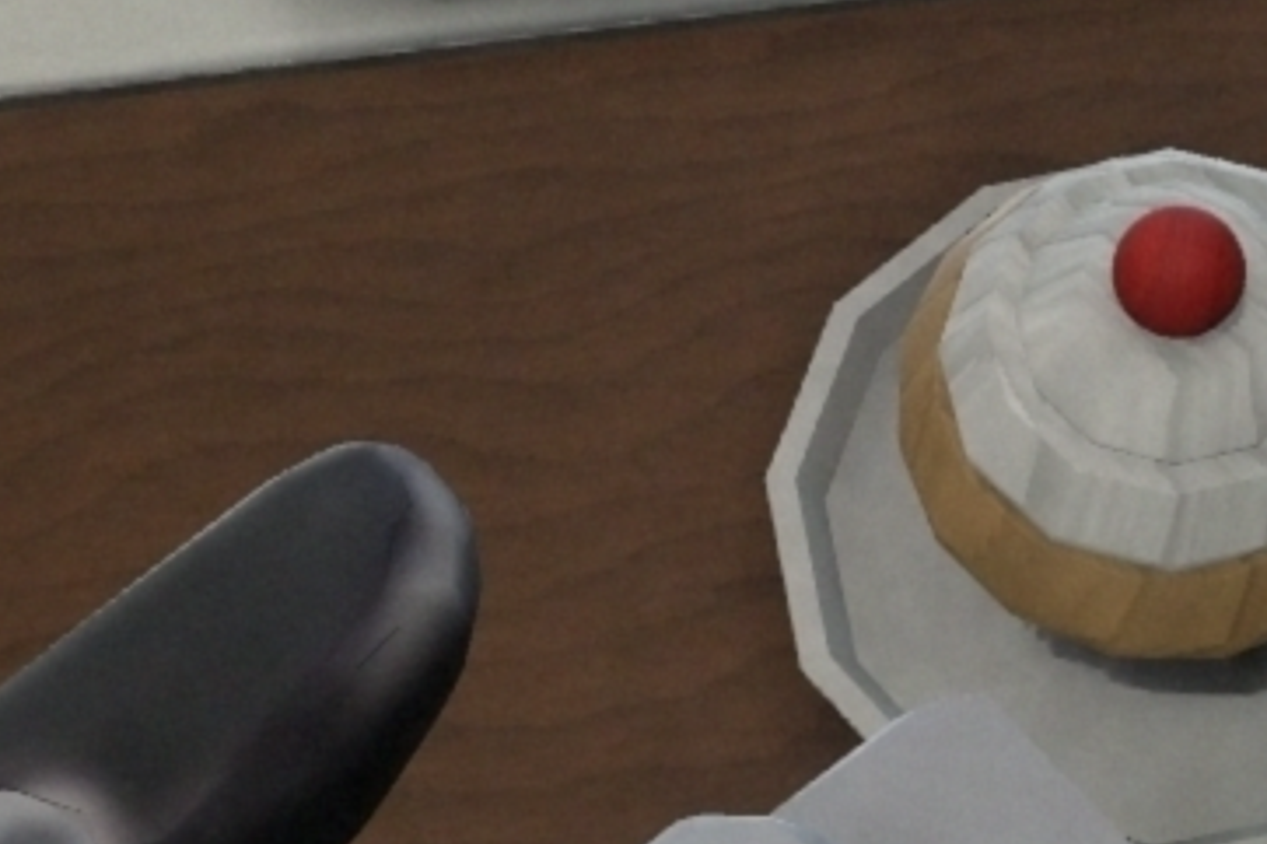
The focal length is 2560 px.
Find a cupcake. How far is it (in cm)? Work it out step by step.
Location: (1097, 320)
Opposite edges: (1071, 637), (1262, 172)
Size in pixels = √((1262 - 1071)² + (637 - 172)²) = 503 px
Real size ≈ 4.4 cm
Depth = focal length × real size / size in pixels = 2560 × 4.4 / 503 = 22.4 cm
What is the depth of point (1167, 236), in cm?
20.5
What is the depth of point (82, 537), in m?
0.26
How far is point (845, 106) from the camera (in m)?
0.28
